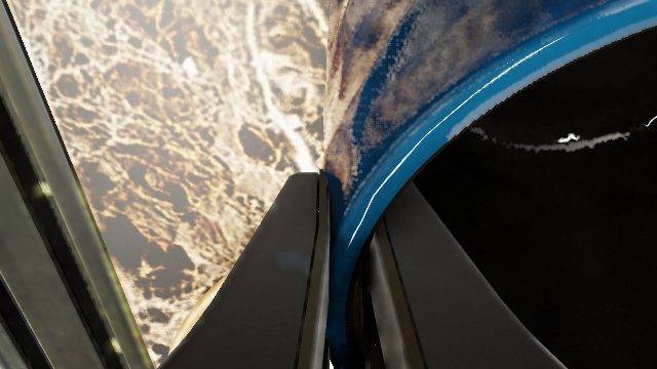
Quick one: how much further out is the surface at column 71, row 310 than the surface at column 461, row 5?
The gap is 20.6 cm.
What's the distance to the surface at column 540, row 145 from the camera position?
Maybe 16.1 cm.
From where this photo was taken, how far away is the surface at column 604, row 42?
Depth: 6.1 cm.
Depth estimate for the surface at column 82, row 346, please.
The depth is 29.5 cm.
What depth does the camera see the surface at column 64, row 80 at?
That's 21.3 cm.
